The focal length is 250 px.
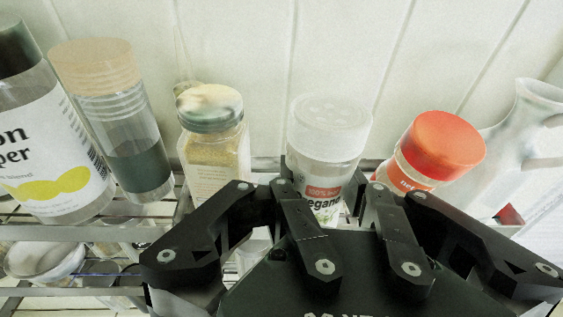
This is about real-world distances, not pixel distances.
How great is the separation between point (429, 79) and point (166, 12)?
218 mm

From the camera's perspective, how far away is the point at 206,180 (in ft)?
0.625

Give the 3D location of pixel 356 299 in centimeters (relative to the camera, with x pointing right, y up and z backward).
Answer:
(2.1, -3.9, -7.0)

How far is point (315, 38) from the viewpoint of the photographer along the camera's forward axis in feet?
0.639

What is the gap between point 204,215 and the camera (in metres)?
0.096

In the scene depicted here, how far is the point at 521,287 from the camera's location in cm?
7.7

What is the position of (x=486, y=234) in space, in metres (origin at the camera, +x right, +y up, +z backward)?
(0.078, -0.029, -0.096)

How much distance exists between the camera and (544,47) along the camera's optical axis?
20.5cm

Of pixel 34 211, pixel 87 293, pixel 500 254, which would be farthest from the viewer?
pixel 87 293

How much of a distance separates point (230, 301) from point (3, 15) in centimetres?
22.2

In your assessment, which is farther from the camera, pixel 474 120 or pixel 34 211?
pixel 474 120

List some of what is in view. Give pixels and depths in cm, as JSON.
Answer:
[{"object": "container", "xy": [332, 111], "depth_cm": 13.1}]

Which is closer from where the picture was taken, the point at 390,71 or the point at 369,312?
the point at 369,312

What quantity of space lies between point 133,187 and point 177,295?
0.586ft

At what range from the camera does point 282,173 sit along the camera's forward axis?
5.42 inches

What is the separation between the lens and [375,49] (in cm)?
20.2

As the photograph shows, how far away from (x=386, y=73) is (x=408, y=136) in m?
0.082

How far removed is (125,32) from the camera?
0.615 ft
